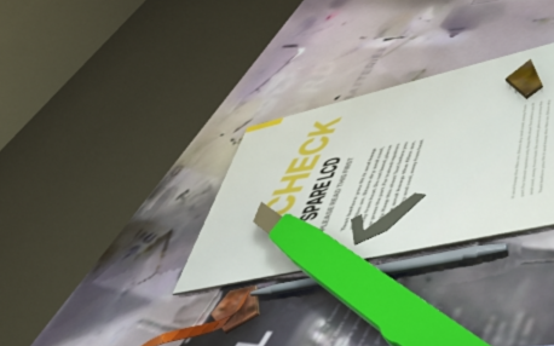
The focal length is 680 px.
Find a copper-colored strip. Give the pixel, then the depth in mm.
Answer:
(228, 311), 270 mm

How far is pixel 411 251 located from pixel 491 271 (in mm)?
33

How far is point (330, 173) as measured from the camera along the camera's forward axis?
300 millimetres

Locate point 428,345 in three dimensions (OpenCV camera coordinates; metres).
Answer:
(0.045, 0.052, 0.197)

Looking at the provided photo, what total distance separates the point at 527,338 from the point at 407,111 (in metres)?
0.14

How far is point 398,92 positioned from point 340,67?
0.06 metres

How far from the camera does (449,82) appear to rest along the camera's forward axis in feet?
0.99

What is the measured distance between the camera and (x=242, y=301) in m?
0.27

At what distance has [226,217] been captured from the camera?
31.6 centimetres

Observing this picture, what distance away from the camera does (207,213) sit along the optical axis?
331mm

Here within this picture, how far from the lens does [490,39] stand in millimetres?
315

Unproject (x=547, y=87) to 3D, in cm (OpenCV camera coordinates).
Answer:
(11.0, -3.5, 26.5)

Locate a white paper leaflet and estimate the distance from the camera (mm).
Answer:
(363, 186), 281 mm

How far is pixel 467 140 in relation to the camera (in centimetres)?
26.8

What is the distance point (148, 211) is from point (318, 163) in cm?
10.0

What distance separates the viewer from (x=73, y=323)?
323 mm

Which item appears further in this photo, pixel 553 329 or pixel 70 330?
pixel 70 330

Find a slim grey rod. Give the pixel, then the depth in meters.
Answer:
(384, 267), 0.238 meters
